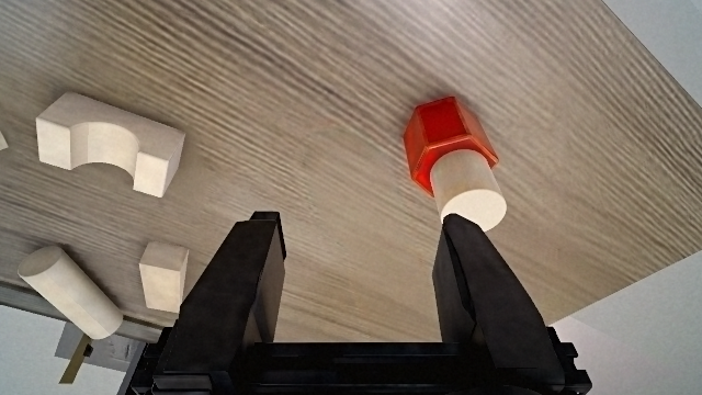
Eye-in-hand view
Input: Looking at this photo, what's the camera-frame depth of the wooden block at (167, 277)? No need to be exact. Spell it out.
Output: Twenty-eight centimetres
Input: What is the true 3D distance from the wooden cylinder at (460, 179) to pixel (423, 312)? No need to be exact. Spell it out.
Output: Twenty-two centimetres
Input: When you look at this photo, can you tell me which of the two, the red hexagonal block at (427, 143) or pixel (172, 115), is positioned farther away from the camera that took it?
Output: Pixel (172, 115)
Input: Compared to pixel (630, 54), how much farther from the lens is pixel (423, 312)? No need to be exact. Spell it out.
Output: Sixteen centimetres
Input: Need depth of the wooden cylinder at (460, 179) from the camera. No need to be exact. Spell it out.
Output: Sixteen centimetres
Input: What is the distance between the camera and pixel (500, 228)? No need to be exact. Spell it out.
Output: Twenty-eight centimetres
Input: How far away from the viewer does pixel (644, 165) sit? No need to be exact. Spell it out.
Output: Twenty-four centimetres
